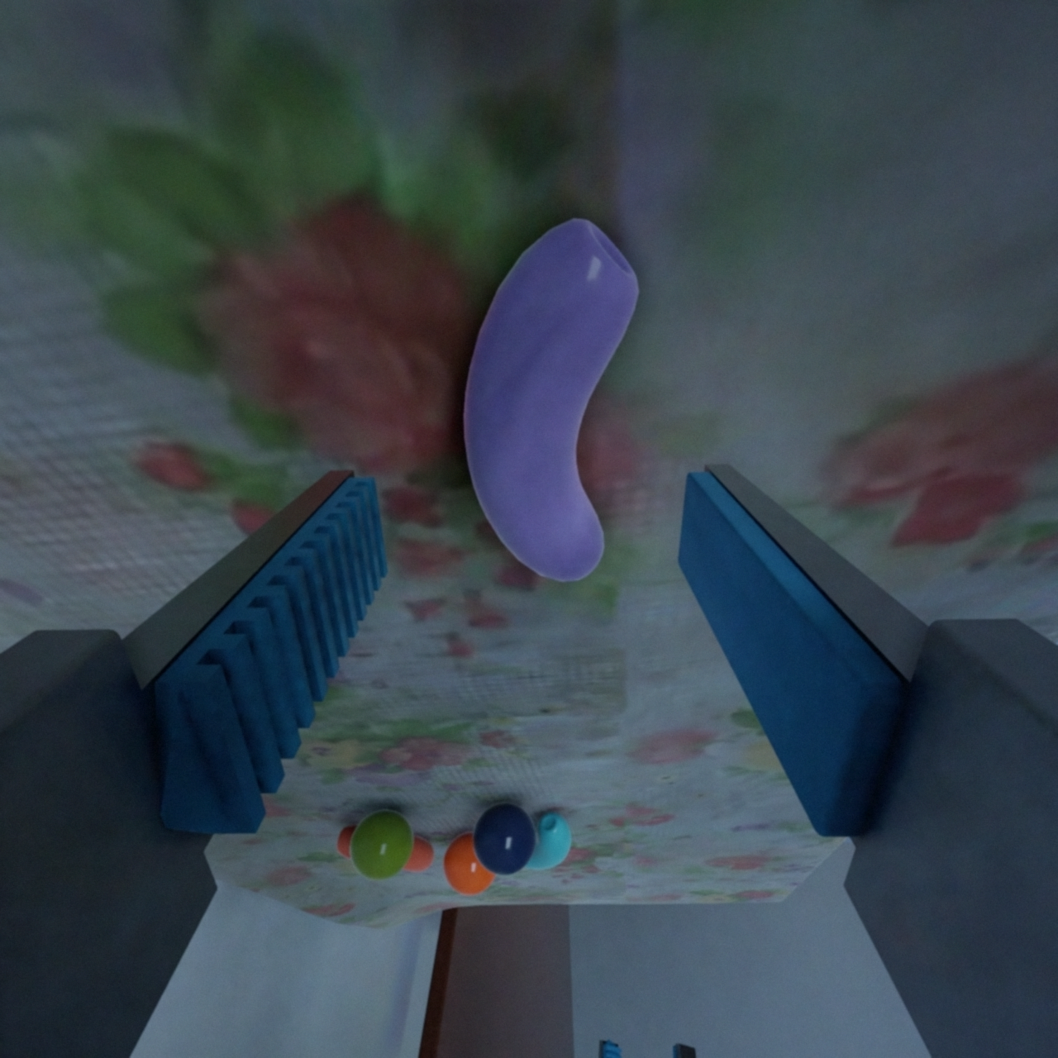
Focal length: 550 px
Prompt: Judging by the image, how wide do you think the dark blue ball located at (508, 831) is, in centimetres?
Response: 3.2 cm

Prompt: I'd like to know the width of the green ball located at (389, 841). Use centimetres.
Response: 3.2 cm

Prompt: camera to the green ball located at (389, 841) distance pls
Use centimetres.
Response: 28.1 cm

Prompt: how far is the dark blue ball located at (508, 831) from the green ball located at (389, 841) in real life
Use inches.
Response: 2.5 in

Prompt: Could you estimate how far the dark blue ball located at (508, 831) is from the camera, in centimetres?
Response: 27.0 cm

